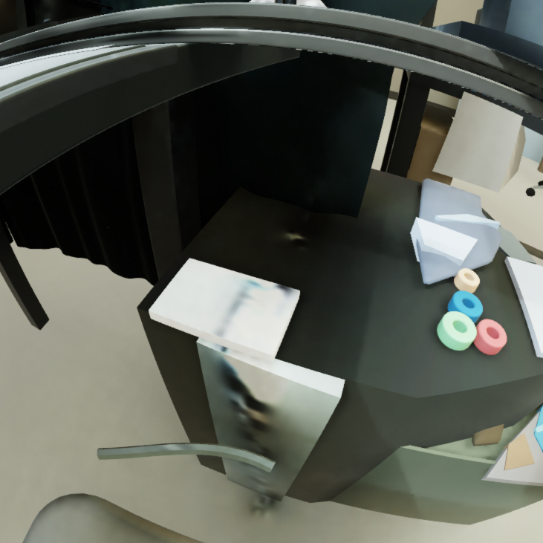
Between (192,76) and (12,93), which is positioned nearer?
(12,93)

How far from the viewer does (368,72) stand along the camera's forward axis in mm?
293

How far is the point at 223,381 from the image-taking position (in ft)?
0.986

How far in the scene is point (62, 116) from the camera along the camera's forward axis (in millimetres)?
86

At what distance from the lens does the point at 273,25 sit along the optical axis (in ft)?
0.394

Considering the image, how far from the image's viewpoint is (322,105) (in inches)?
13.03

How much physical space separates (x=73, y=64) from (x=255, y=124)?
309 mm

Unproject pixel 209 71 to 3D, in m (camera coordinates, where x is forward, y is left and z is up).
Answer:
(0.158, 0.034, 0.107)

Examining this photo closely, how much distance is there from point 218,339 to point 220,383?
0.221 ft

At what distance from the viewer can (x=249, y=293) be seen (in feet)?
0.976

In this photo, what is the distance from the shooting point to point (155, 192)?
1.177 feet

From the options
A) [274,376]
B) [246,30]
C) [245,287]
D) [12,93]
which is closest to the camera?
[12,93]

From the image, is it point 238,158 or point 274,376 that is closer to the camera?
point 274,376

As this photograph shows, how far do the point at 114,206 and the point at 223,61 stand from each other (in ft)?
1.620

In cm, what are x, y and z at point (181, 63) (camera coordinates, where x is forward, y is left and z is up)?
(13.4, 4.2, 9.7)

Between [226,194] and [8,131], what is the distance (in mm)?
430

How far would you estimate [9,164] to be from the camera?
0.240ft
